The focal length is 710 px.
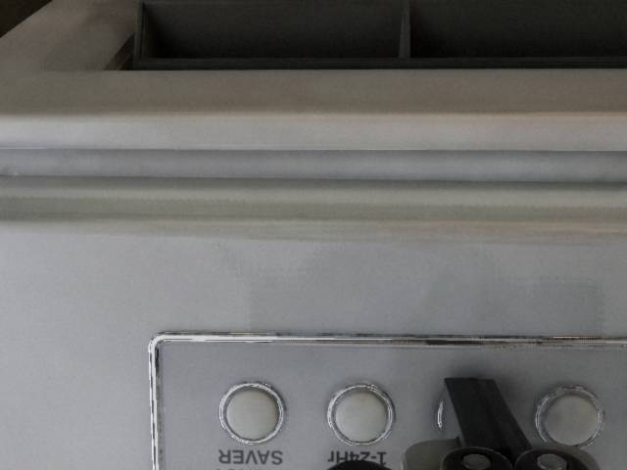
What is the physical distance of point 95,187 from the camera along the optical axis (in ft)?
0.573

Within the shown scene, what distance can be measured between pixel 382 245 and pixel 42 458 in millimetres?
97

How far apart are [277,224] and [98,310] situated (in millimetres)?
47

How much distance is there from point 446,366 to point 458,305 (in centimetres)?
1.5

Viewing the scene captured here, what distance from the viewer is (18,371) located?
0.169 metres

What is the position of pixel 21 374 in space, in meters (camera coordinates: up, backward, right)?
(-0.033, -0.169, -0.070)

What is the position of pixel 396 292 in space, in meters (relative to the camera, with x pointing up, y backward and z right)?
(-0.013, -0.162, 0.019)

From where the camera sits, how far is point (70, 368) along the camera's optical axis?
0.168 m

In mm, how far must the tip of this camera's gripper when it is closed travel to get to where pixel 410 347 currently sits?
21

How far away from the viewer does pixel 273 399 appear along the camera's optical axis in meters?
0.167

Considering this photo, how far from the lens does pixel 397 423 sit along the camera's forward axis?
6.55 inches

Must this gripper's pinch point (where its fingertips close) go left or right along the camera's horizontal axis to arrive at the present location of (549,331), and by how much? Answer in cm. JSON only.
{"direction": "right", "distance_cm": 1.8}

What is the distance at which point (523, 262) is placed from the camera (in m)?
0.160

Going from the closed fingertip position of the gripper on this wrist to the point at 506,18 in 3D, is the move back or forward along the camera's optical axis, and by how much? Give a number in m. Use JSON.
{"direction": "forward", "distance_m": 0.052}

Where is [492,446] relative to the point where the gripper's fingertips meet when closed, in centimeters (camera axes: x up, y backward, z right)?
(0.4, 3.6, -0.3)

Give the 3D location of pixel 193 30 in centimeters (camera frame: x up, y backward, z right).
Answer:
(6.4, -22.3, -3.8)

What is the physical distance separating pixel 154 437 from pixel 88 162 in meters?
0.070

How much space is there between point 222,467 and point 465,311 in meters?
0.069

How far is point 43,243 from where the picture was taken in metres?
0.164

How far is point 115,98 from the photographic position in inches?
6.81

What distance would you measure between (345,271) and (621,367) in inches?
2.63

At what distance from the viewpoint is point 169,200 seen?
17.0 centimetres
